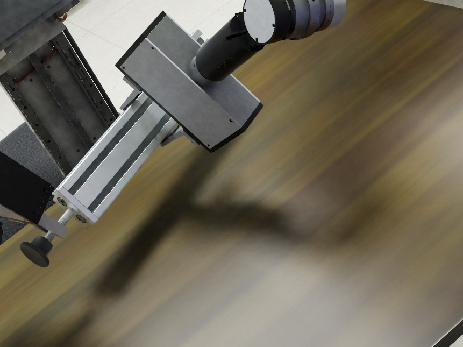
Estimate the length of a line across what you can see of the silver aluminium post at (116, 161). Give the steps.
True span ≈ 6.1 cm
Edges: (95, 143), (133, 176)
Span in the image = √((133 − 95)² + (176 − 143)²) = 50 px
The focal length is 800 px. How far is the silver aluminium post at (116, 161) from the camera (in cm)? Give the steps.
Depth = focal length × true span ÷ span in the image = 800 × 6.1 ÷ 50 = 97.6 cm
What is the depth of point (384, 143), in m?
0.991
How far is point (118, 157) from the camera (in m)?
0.965
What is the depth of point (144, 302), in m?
0.969
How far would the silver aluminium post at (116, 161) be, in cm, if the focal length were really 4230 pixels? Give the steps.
Depth = focal length × true span ÷ span in the image = 4230 × 6.1 ÷ 50 = 516.1 cm
